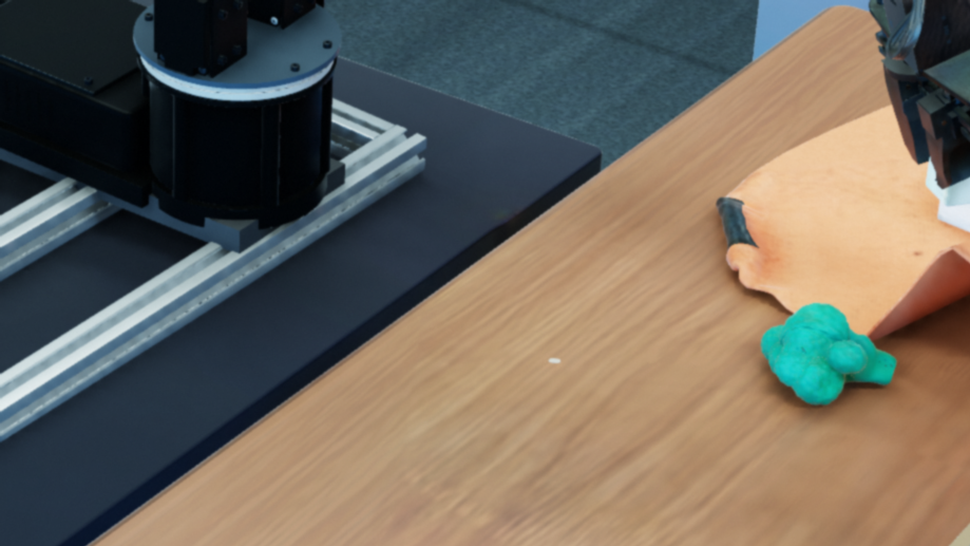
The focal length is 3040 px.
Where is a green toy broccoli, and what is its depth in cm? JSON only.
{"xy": [795, 357], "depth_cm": 131.9}
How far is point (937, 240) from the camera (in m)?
1.452
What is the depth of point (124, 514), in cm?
132.0
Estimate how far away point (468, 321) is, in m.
1.367
